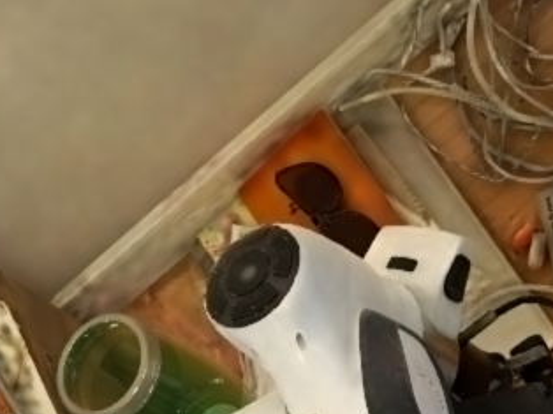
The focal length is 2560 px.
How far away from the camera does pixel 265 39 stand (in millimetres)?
2062

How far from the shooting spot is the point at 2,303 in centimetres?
202.0

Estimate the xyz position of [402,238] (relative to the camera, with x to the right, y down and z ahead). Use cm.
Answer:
(8.0, 2.0, 162.7)

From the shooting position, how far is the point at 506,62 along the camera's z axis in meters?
2.08

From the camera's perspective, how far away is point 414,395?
57.73 inches

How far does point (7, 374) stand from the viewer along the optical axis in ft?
6.54

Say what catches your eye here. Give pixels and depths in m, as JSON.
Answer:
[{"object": "tangled whitish cables", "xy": [481, 104], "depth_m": 2.021}]

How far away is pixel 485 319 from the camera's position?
161.7cm

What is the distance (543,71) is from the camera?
205.7 cm

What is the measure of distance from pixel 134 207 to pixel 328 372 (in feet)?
2.28

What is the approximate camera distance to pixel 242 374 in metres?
2.10

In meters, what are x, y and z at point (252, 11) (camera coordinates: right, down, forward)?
(-0.019, -0.155, 2.033)
